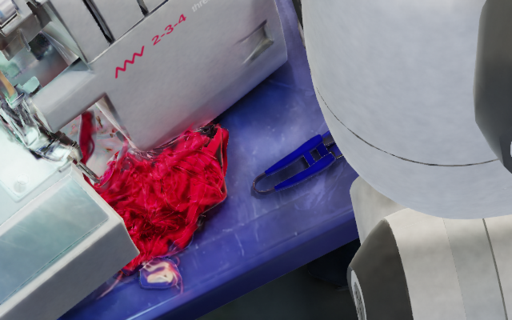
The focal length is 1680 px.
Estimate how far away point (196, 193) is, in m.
1.15
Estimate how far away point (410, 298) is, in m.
0.82
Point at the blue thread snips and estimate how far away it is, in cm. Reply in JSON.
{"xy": [328, 139], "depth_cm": 117.5}
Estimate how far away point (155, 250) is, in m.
1.16
